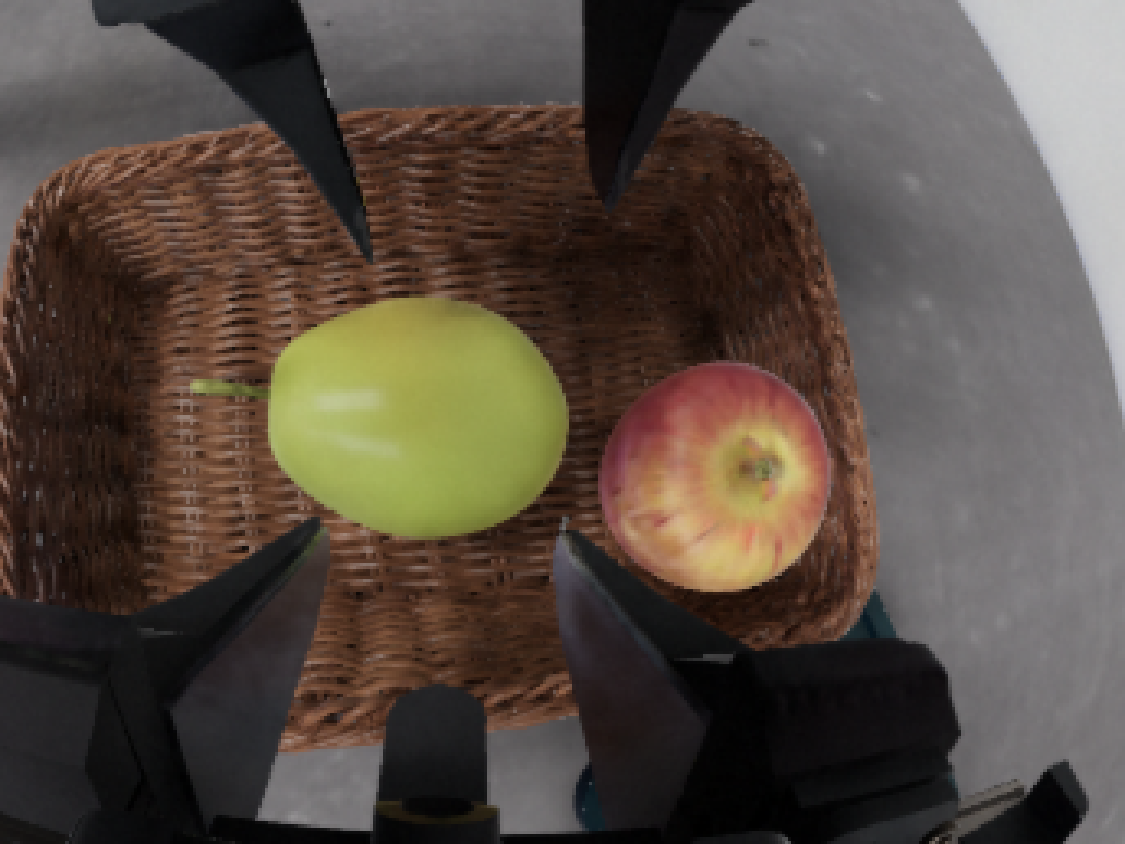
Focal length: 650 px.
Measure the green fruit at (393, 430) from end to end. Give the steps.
Real size ≈ 7.6 cm
Edges: (291, 478), (545, 361)
Size in the image = √((545 - 291)² + (478 - 361)²) = 280 px
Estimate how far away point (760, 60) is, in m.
0.30
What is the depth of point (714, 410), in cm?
17.5
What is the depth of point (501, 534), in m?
0.23
